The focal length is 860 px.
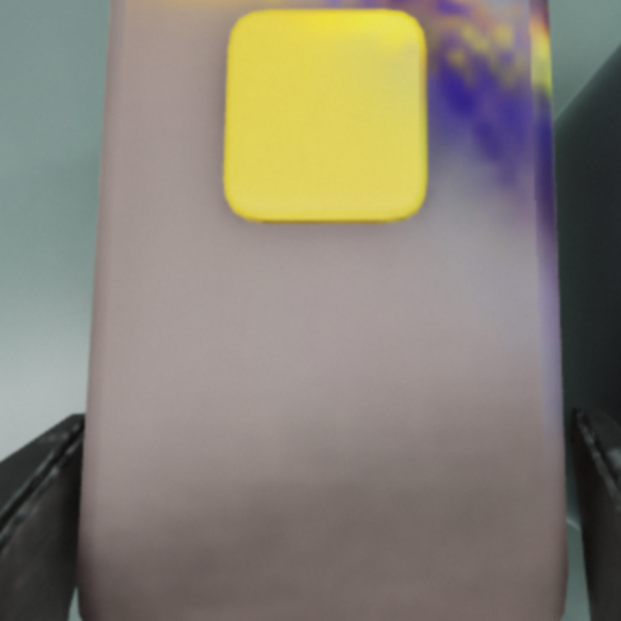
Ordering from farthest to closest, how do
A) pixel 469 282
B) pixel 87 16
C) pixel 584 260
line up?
pixel 87 16 > pixel 584 260 > pixel 469 282

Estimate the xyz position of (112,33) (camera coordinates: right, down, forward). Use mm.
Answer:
(-24, -35, 106)

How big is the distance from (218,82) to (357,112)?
0.018 m

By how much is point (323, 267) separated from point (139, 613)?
0.043 meters

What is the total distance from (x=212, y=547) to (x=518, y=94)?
0.207ft

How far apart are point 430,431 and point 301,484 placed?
0.051 feet

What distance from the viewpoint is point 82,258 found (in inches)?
7.88

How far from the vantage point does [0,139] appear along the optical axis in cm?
20.4

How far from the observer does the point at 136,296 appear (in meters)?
0.104

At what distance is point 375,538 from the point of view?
3.92 inches

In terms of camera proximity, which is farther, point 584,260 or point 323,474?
point 584,260

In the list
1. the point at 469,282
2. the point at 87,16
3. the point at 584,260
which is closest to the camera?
the point at 469,282

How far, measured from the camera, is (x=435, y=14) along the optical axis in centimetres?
10.2

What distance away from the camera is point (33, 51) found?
0.204m

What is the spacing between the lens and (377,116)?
9.9 centimetres

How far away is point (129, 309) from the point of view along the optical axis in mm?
104

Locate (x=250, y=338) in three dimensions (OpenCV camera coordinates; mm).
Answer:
(-7, 3, 102)

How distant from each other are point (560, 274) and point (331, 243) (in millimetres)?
80

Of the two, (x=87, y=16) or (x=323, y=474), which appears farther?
(x=87, y=16)

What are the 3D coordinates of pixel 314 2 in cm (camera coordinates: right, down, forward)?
(0.0, -3.8, 10.4)

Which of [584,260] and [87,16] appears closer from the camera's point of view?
[584,260]

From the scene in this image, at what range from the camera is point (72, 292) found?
0.200 metres

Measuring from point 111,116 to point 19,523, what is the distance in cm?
4.7
